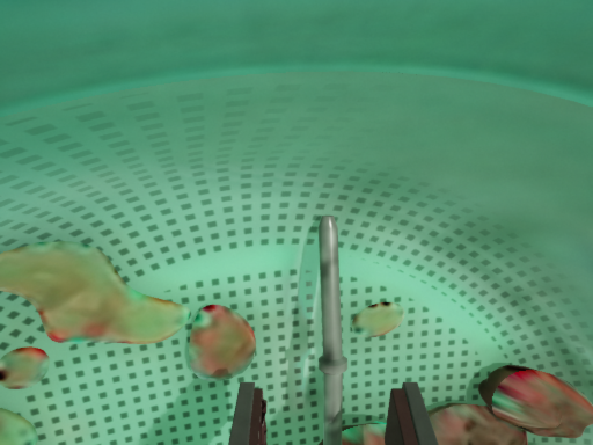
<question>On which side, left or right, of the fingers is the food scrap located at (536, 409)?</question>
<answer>right</answer>
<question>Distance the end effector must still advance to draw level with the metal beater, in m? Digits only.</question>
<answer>0.008</answer>
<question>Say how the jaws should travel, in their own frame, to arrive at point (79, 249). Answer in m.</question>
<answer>0.057 to the left, 0.042 up, 0.011 forward</answer>
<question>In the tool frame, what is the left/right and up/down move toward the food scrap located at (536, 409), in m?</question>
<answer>0.061 to the right, 0.014 down</answer>
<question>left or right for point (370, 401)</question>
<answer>right</answer>
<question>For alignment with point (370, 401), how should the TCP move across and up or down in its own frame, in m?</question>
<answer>0.016 to the right, 0.026 down</answer>
